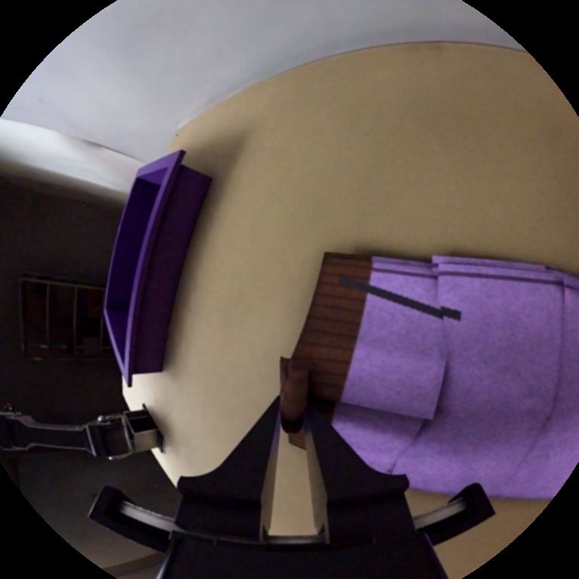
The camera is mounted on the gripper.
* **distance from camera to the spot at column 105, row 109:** 335 millimeters.
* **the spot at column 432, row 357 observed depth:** 100 millimeters.
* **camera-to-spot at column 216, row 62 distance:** 238 millimeters.
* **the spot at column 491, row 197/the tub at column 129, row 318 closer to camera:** The spot at column 491, row 197.
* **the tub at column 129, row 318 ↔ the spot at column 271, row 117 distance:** 325 millimeters.
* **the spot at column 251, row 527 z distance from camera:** 46 millimeters.
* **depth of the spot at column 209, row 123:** 343 millimeters.
